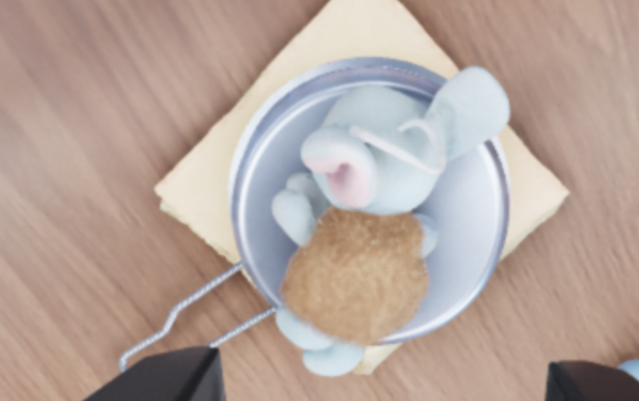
Looking through the camera, the cloth at (205,198) is about 0.231 m away.
The distance between the lens and the surface at (129,41) is 0.228 m.
The camera's distance to the surface at (577,264) comes out to 0.236 m.
The camera is separated from the surface at (481,8) by 0.221 m.
